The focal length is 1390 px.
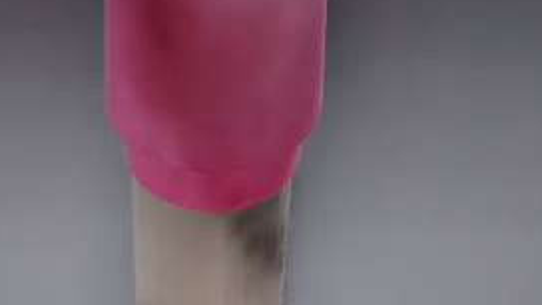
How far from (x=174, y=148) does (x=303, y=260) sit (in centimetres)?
3.7

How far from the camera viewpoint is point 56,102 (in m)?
0.13

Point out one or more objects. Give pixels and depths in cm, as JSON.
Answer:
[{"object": "pink capped marker", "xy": [226, 262], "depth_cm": 12.3}]

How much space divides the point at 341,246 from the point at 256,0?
48 millimetres

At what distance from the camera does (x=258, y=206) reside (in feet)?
0.39

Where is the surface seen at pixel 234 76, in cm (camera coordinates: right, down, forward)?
(-0.3, -0.6, 10.6)

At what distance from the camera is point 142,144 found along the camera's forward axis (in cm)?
11.3

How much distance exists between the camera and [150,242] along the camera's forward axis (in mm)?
125

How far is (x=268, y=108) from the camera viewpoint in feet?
0.36

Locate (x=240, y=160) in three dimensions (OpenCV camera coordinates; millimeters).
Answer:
(-2, 1, 112)

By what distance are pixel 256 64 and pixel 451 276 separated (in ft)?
0.17

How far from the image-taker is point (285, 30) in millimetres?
105

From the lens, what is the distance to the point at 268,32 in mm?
104

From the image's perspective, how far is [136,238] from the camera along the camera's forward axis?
128 millimetres
